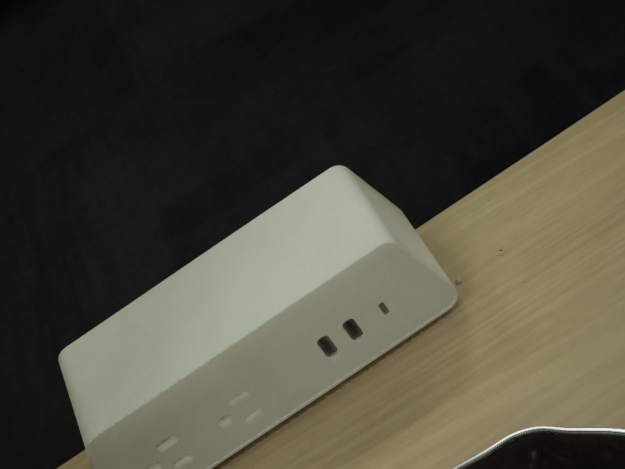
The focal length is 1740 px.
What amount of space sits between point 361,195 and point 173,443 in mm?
143

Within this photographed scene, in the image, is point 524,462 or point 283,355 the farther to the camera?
point 283,355

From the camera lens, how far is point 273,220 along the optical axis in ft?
2.696

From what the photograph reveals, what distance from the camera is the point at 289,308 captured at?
77.1 cm

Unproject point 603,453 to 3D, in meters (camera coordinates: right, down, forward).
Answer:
(0.100, 0.075, 0.598)

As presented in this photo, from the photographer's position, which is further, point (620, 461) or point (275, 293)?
point (275, 293)

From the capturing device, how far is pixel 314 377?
795 mm

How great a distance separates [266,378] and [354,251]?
0.071 m

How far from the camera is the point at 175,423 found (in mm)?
785

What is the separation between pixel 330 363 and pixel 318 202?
0.252 feet

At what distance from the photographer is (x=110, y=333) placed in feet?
2.708

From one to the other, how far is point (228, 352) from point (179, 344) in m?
0.029

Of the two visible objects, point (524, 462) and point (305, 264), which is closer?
point (524, 462)

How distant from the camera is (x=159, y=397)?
2.544ft

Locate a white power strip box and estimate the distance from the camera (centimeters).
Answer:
(212, 389), 78.2 centimeters

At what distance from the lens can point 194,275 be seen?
2.700 ft

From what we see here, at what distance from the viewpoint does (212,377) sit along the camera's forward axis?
77.8 centimetres

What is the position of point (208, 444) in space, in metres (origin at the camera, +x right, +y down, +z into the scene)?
(-0.048, 0.096, 0.797)
